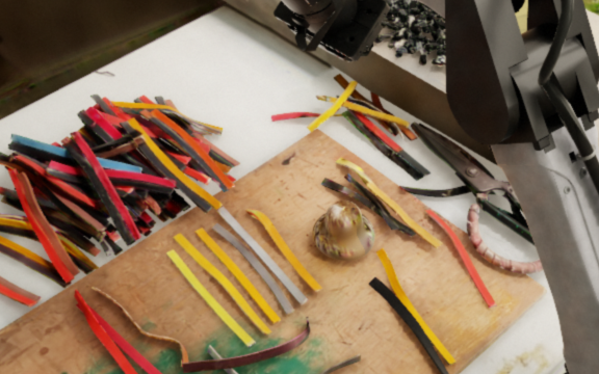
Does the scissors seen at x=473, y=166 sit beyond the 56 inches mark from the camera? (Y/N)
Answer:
N
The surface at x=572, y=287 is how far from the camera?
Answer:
around 29 inches
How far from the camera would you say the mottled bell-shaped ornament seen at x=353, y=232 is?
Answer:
around 40 inches
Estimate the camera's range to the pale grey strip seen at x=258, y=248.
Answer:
around 41 inches
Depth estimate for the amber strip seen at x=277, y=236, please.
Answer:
around 41 inches
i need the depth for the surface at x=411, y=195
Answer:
around 43 inches
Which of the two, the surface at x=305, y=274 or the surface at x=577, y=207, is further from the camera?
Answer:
the surface at x=305, y=274
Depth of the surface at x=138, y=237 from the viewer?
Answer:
around 40 inches
